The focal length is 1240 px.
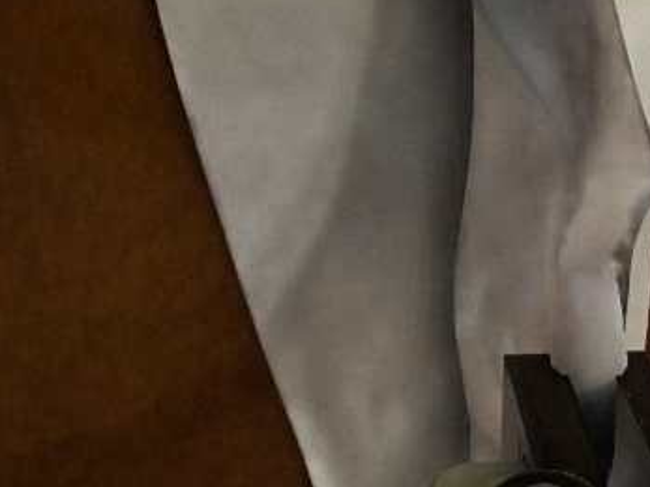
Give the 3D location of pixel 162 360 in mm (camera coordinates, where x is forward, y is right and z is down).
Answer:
(202, -27, 19)

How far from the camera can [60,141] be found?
0.570 ft

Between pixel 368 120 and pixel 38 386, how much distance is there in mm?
66

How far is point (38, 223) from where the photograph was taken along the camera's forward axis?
0.18m

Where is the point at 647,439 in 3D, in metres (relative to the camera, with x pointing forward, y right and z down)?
(0.138, 0.037, 0.022)

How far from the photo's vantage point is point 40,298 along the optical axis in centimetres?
18.4

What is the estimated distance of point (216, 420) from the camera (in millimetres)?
216

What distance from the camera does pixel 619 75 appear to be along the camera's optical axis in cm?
15.6

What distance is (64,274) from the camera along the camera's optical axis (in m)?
0.18

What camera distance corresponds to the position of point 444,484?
0.14 m

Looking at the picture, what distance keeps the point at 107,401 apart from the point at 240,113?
52mm

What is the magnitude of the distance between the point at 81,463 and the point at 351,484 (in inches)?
2.37

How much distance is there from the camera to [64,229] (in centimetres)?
18.0

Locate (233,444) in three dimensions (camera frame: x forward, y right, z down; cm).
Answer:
(22.1, -1.6, 3.6)

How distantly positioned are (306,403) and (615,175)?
3.33 inches

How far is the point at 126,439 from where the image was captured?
0.676ft
